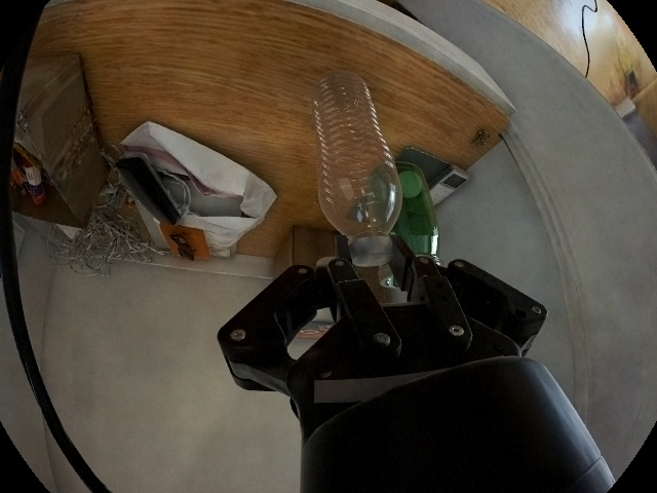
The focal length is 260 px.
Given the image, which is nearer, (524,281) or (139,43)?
(139,43)

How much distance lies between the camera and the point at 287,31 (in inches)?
7.06

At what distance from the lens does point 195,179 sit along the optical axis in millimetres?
317

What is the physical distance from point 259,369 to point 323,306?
2.14 inches

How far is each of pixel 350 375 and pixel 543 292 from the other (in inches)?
11.96

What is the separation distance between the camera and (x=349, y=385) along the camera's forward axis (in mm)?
63

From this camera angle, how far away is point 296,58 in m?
0.208

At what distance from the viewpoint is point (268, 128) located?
0.296 metres

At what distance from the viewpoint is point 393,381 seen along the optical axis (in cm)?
6.4

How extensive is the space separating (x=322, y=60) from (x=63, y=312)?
0.813 meters

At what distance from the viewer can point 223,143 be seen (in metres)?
0.310

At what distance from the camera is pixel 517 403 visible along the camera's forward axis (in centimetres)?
2.9

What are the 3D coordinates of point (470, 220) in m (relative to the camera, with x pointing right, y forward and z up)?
(0.225, 0.361, 0.041)

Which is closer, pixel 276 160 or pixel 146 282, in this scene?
pixel 276 160

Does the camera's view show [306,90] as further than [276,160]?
No

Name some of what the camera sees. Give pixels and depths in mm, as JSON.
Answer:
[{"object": "dark case", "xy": [128, 166], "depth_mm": 266}, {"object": "grey booklet", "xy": [427, 165], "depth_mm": 361}, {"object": "clear plastic water bottle", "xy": [376, 191], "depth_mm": 153}]

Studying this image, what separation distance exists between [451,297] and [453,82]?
268 mm

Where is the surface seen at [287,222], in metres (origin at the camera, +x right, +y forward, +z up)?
(-0.084, 0.522, 0.050)
